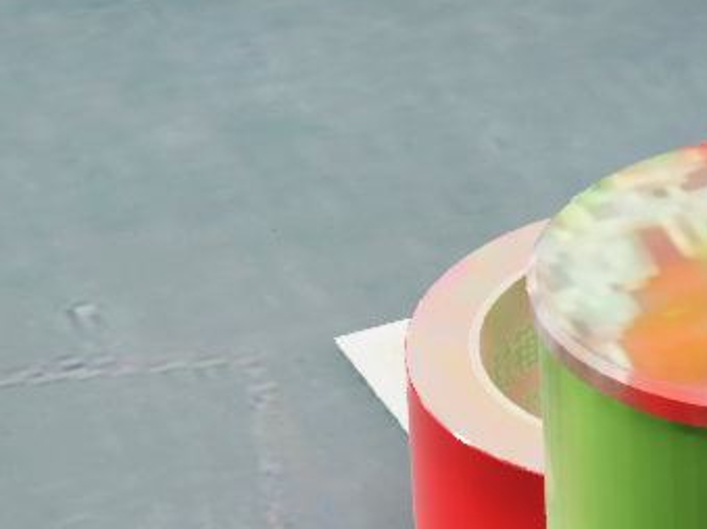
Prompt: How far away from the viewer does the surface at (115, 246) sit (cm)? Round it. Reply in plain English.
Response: The depth is 107 cm.

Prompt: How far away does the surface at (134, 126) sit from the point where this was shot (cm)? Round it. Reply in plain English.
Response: About 111 cm from the camera.

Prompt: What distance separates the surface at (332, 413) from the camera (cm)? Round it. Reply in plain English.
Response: Roughly 100 cm.

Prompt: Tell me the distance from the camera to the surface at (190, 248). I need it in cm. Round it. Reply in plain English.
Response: Somewhere near 106 cm.

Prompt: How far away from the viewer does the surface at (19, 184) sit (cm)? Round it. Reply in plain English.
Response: The depth is 109 cm.

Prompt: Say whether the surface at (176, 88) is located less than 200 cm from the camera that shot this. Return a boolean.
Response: true

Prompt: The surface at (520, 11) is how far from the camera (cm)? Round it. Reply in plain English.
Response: Maybe 115 cm.

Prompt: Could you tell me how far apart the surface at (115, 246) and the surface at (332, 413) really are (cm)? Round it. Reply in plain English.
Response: Estimated: 9 cm.

